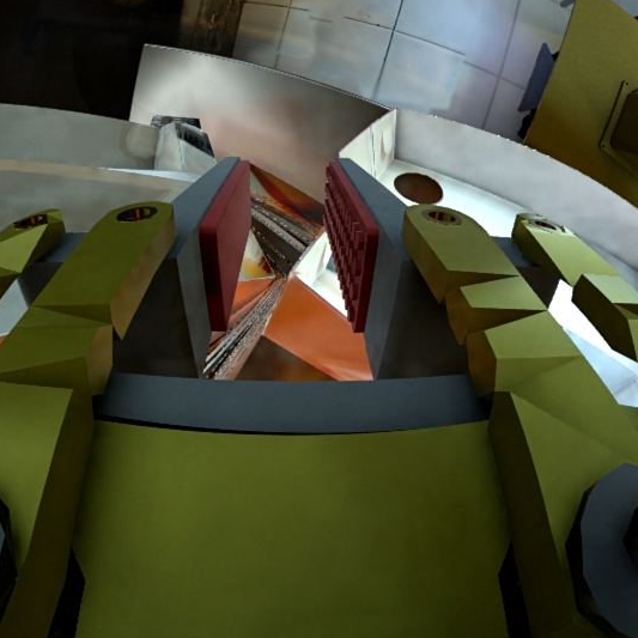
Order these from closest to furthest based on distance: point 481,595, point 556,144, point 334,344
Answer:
point 481,595 < point 334,344 < point 556,144

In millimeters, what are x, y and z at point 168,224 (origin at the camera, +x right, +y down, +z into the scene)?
(-19, -12, 41)

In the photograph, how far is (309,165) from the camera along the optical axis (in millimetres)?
291

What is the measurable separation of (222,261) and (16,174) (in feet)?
0.427

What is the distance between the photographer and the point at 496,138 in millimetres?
217

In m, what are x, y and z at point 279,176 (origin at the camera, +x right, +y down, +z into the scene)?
(-0.035, -0.129, 0.302)

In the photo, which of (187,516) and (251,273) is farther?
(251,273)

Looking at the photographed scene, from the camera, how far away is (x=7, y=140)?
140 mm

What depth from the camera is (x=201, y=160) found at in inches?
8.80

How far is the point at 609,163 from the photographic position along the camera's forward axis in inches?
21.25

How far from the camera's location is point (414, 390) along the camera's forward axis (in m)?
0.027

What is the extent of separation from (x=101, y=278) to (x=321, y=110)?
0.950 feet

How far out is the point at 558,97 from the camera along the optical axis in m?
0.505

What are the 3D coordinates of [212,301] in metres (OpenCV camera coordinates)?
(-0.019, -0.003, 0.061)

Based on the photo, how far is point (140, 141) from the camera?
234mm

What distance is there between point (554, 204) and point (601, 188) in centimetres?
4.1

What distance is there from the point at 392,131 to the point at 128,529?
0.287 metres

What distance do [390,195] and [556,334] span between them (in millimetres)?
51

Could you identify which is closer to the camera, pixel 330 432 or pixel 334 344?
pixel 330 432

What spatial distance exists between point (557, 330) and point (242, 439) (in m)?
0.027

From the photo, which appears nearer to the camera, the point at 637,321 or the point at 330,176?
the point at 637,321

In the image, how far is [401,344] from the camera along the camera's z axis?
0.052m

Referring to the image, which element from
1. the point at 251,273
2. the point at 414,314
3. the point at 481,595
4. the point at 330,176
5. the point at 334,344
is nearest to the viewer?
the point at 481,595
